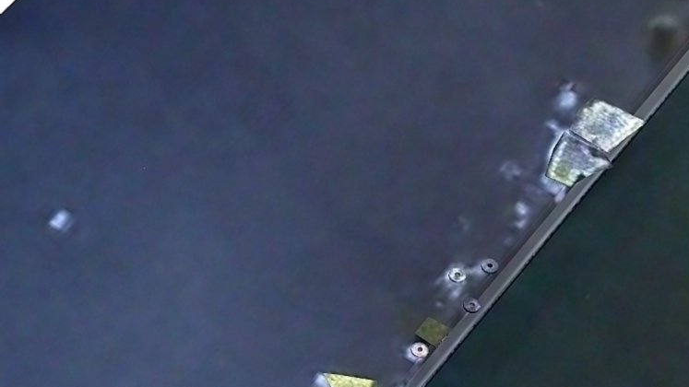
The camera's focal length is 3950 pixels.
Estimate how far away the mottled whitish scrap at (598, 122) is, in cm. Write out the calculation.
Physical size ≈ 2.0 cm
Opposite edges: (577, 112), (626, 137)
Size in pixels = sqrt((626 - 577)^2 + (137 - 112)^2) = 55 px
Distance from the camera = focal length * physical size / size in pixels = 3950 * 2.0 / 55 = 143.6 cm
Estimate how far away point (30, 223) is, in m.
1.34
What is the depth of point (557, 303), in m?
1.40
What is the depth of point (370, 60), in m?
1.41
